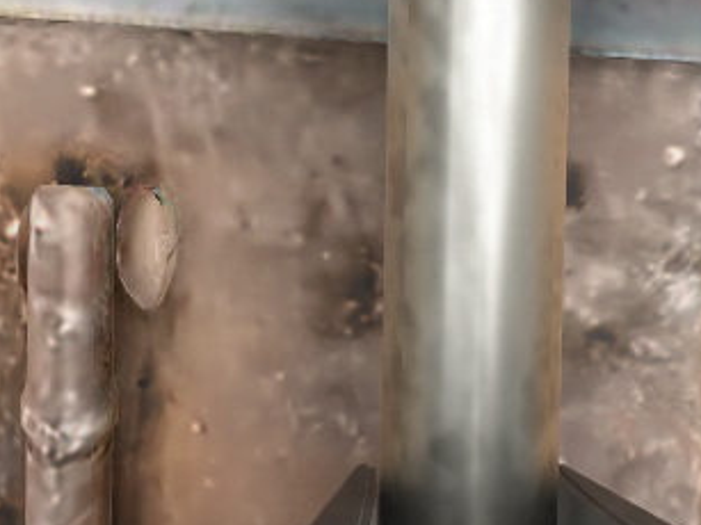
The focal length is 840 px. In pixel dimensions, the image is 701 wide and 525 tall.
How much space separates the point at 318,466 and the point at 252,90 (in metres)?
0.07

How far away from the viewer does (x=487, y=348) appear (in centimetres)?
9.2

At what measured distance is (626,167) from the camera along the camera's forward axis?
0.474 feet

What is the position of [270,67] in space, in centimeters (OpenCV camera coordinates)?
(-1.3, -3.3, 14.5)

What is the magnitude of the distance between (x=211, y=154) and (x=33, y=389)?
0.05 metres

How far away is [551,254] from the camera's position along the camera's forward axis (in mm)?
94

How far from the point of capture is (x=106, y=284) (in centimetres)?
14.0

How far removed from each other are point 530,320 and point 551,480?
21mm

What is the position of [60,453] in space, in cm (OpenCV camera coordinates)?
(-4.7, 3.1, 13.7)

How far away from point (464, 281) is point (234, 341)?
0.07m

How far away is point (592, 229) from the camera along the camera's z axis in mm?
147

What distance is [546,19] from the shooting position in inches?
3.49

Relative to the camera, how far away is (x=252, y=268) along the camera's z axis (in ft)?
0.50

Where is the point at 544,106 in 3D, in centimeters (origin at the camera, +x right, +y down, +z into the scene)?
(2.1, -1.7, 9.0)

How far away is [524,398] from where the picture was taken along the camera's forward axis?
9.4cm

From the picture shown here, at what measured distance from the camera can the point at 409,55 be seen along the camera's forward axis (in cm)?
9.1

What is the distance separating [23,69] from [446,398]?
9.9 centimetres

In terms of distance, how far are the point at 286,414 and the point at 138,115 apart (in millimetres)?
59
